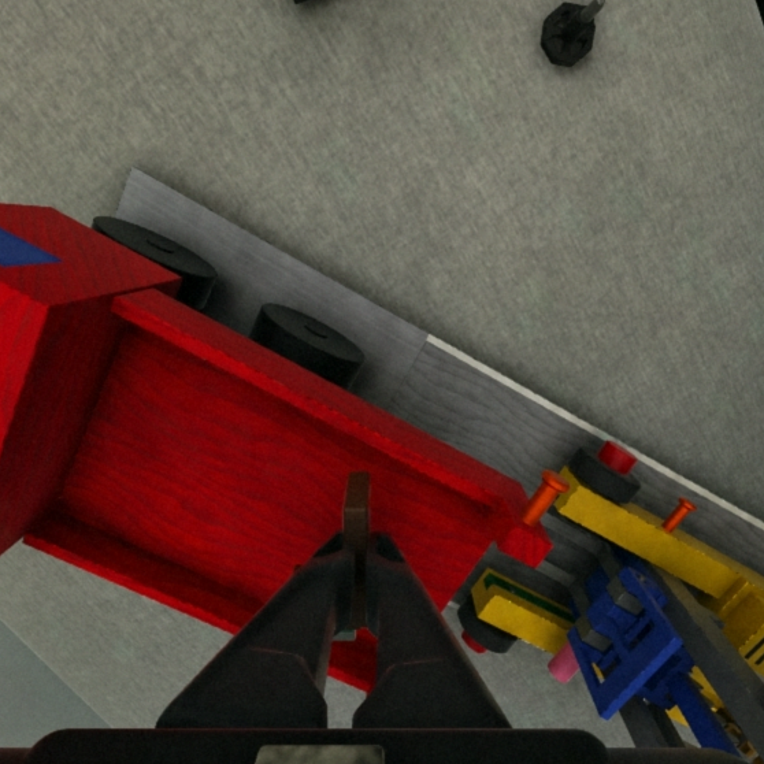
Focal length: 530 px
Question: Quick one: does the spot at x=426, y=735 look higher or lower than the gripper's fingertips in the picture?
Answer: lower

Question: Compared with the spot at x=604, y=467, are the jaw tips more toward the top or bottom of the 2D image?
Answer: bottom

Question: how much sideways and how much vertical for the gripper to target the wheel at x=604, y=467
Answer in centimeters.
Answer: right by 9.7 cm / up by 0.4 cm

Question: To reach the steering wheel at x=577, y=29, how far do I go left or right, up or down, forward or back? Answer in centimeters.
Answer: right by 7.8 cm / up by 16.9 cm / forward by 8.7 cm

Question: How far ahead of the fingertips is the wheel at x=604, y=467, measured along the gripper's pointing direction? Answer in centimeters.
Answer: 7.9 cm

